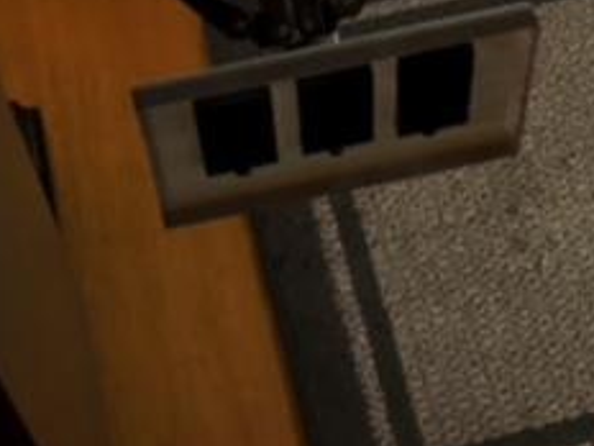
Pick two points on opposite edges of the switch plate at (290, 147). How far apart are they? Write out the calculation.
Physical size ≈ 17.9 cm
Edge pixels: (146, 157), (532, 76)
Apparent size = √((532 - 146)² + (157 - 76)²) = 394 px
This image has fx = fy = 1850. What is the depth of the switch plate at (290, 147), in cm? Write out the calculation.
Distance from the camera = focal length × physical size / apparent size = 1850 × 17.9 / 394 = 84.0 cm
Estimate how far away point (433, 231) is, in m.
2.064
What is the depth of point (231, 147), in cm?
83.2
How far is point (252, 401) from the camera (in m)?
2.005
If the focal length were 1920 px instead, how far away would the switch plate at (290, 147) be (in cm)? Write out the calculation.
Distance from the camera = focal length × physical size / apparent size = 1920 × 17.9 / 394 = 87.2 cm
